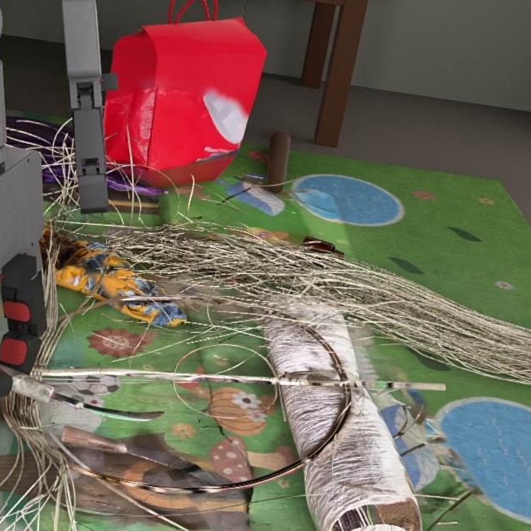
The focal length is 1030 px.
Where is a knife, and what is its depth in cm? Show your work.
Location: (94, 440)
Endpoints: (62, 434), (209, 474)
Span in the image = sqrt((209 - 62)^2 + (474 - 434)^2) = 152 px
True span: about 21.0 cm
Depth = focal length * true span / span in the image = 1030 * 21.0 / 152 = 142.3 cm
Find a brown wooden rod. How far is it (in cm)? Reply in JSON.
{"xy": [280, 138], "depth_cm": 264.7}
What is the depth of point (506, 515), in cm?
143.1
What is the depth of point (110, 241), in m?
2.007
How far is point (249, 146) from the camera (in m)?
2.717
